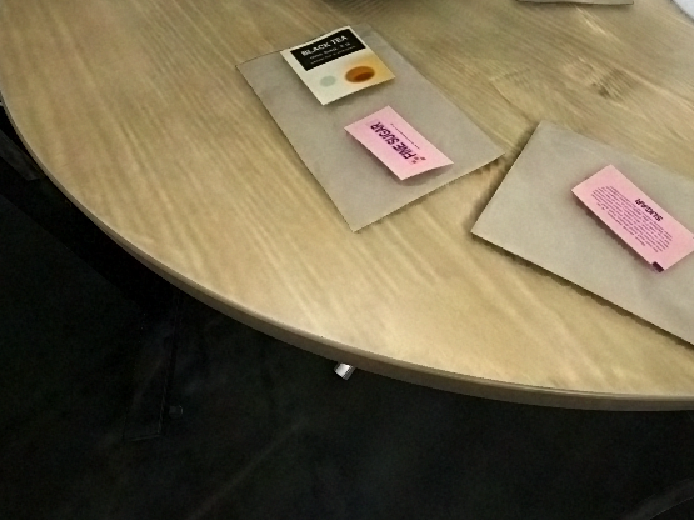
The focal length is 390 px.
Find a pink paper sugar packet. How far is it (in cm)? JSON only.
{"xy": [640, 229], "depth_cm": 20.2}
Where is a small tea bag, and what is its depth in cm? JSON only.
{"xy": [340, 61], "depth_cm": 26.8}
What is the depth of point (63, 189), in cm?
22.0
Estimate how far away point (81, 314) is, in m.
0.96
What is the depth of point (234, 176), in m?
0.23
